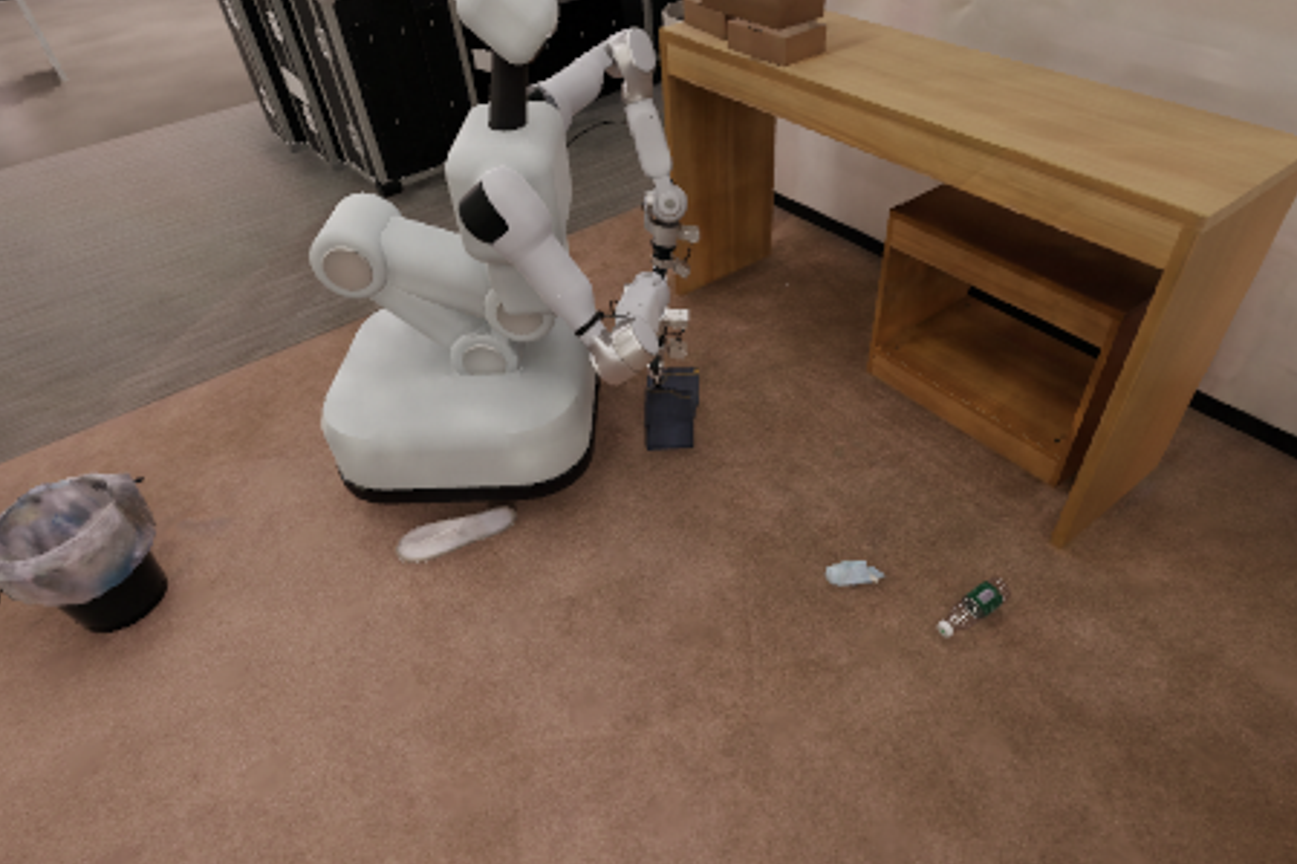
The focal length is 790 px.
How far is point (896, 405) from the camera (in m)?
2.076
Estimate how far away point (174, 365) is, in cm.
237.3
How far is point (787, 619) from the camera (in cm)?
161.3
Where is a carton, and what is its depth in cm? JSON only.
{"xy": [801, 1], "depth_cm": 172.7}
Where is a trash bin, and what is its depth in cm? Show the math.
Location: (79, 573)
Edges: (53, 482), (84, 629)
Size in the image = sqrt((84 - 53)^2 + (629 - 482)^2) = 150 px
Physical size ≈ 31.3 cm
Depth = focal length * physical size / size in the image = 790 * 31.3 / 150 = 164.8 cm
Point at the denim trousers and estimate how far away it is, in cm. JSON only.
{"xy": [660, 405], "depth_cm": 204.9}
